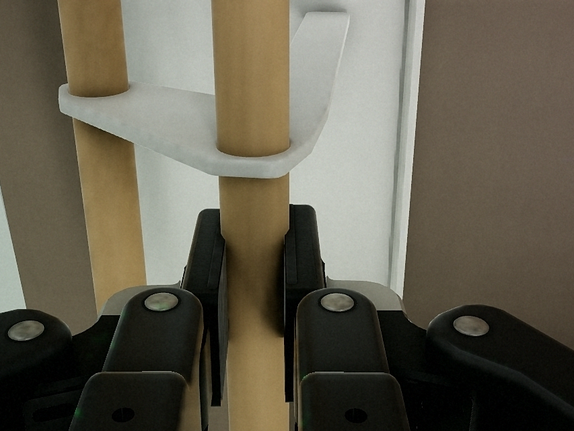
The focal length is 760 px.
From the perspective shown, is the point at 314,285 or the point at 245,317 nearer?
the point at 314,285

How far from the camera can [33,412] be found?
0.340 ft

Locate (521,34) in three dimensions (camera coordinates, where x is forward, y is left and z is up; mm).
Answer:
(286, -88, 68)

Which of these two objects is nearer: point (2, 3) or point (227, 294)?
point (227, 294)

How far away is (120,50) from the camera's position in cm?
15.9

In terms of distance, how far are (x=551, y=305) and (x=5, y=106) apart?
9.78 inches

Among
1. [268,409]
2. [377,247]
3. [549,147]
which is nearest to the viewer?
[268,409]

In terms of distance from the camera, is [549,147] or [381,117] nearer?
[381,117]

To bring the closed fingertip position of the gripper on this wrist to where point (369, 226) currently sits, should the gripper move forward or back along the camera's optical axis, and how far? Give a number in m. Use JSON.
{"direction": "forward", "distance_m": 0.118}

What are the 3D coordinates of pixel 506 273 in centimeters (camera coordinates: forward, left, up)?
(32.8, -9.4, -2.5)

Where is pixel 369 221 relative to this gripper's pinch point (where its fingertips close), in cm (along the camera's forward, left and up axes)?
(11.7, -3.6, 0.5)

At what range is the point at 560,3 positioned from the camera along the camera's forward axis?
0.28 meters

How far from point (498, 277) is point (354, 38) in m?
0.14

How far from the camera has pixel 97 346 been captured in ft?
0.37

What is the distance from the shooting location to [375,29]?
24.5 centimetres

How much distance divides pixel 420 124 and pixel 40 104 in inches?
6.16

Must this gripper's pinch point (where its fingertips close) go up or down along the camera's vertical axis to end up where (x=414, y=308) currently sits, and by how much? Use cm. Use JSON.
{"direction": "down", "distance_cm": 3.4}

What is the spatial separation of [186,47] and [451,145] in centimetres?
11.6

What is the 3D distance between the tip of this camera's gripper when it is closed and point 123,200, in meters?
0.04

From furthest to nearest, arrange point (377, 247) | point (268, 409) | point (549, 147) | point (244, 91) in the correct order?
point (549, 147) → point (377, 247) → point (268, 409) → point (244, 91)

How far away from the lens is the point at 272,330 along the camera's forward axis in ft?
0.47

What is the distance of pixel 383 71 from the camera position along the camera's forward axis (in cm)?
25.1

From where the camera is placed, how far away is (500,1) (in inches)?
11.08

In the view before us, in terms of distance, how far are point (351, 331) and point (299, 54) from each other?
0.344 feet

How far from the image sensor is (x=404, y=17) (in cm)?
24.2

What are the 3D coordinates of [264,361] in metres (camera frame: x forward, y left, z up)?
(0.146, 0.004, -0.028)
